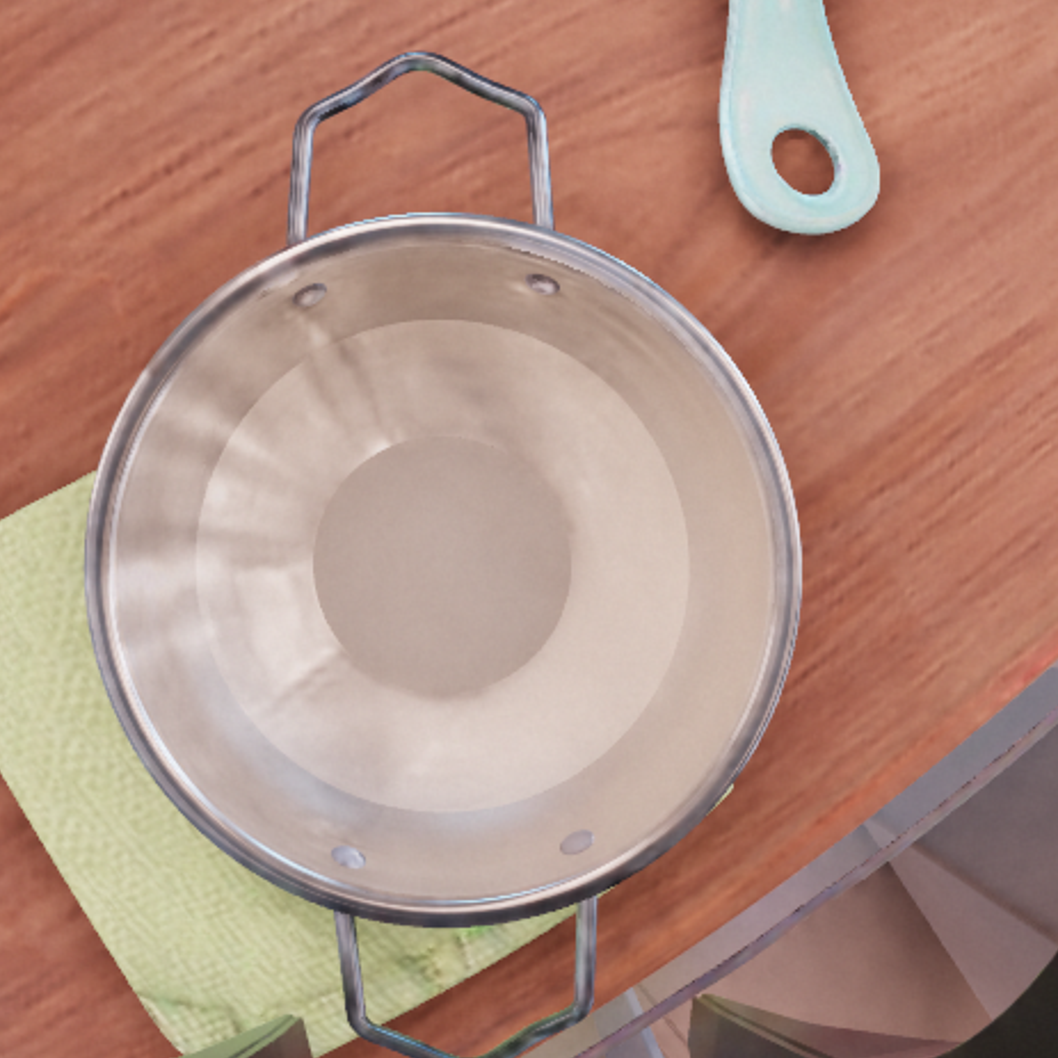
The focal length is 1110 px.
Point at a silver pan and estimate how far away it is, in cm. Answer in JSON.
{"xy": [348, 490], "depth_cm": 17.3}
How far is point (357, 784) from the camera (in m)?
0.16
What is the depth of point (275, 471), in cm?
16.9
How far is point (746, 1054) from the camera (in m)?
0.11
